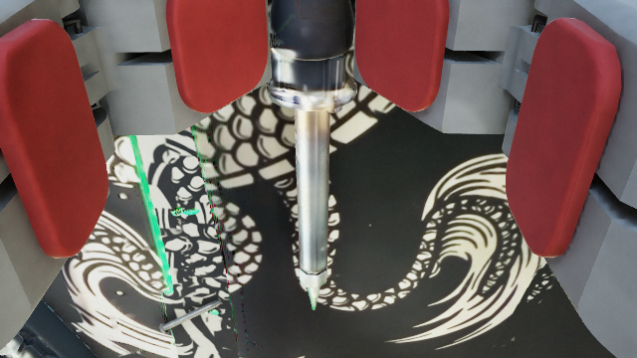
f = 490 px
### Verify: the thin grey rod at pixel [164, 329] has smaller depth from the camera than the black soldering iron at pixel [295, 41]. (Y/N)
N

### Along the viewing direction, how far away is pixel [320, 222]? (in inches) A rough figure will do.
Around 7 in.

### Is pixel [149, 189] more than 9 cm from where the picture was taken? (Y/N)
Y

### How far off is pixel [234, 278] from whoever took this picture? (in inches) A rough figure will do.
Estimated at 8 in.

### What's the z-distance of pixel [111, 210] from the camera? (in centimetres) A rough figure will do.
It's 19 cm away.

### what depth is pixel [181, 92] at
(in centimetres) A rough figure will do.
About 10 cm from the camera.

